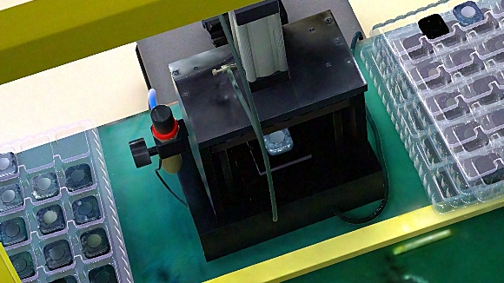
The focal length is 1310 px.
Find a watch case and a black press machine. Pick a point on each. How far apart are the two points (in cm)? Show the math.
Watch case: pixel (87, 213), depth: about 196.2 cm
Black press machine: pixel (315, 55), depth: about 173.8 cm
Gap in the image plane: about 41.5 cm
Depth gap = 196.2 - 173.8 = 22.4 cm
Total distance = sqrt(gap in the image plane^2 + depth gap^2) = sqrt(41.5^2 + 22.4^2) = 47.2 cm
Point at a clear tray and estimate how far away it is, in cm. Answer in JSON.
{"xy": [500, 104], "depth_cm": 193.4}
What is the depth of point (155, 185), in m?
2.00
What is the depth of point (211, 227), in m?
1.84
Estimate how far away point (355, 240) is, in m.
1.90
